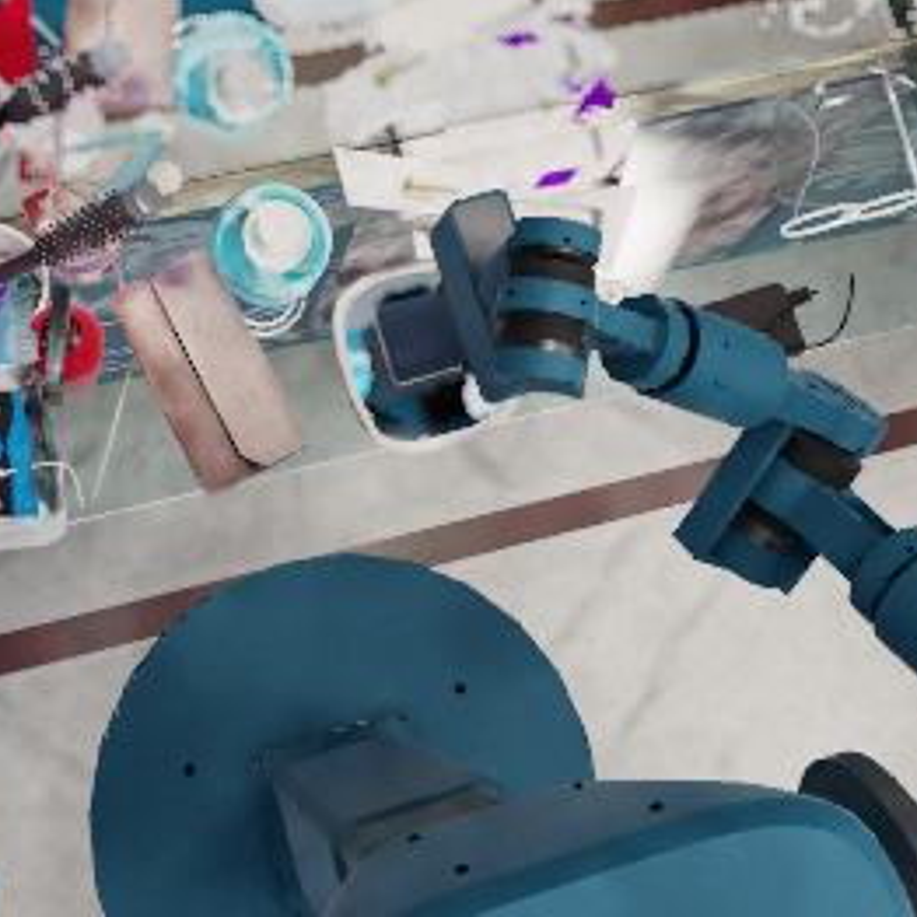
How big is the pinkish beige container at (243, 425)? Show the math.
Real size ≈ 18.3 cm
Edge pixels: (155, 269), (259, 472)
Size in pixels = sqrt((259 - 155)^2 + (472 - 269)^2) = 228 px
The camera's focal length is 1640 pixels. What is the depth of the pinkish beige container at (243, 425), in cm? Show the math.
Distance from the camera = focal length * real size / size in pixels = 1640 * 18.3 / 228 = 131.6 cm
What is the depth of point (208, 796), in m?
1.76
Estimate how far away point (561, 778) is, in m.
1.81
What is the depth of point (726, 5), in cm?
124.5
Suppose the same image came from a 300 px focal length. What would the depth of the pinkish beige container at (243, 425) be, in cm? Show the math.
Distance from the camera = focal length * real size / size in pixels = 300 * 18.3 / 228 = 24.1 cm
